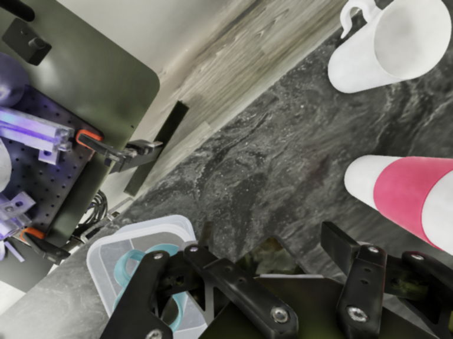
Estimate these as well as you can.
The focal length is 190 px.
Q: lateral offset of the point at (409,210) from the end effector's fingertips. Give it in m. Round it.
0.14 meters to the right
The white cup at (393,45) within 0.11 meters of the fingers' ends?
Nope
Robot, how far are your fingertips from the point at (316,178) in m? Round it.
0.16 meters
In the left-right direction, how far is the point at (422,172) from the fingers in m? Round it.
0.15 meters to the right
